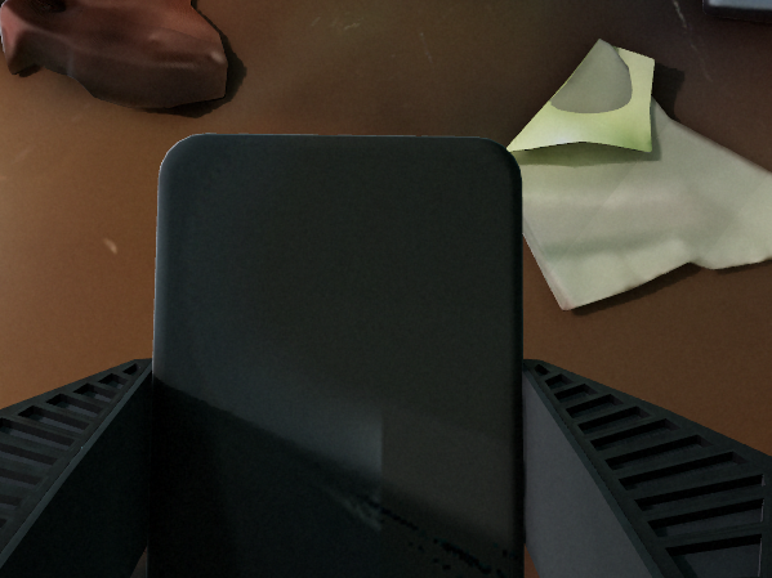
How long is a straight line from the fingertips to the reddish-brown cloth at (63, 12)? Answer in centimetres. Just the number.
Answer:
25.1
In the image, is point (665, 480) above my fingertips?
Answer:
no
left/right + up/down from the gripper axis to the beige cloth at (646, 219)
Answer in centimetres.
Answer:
11.7 to the right and 1.4 up
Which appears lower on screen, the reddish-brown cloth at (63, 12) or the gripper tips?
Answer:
the gripper tips
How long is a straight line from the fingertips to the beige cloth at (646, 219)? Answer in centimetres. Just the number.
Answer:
19.0
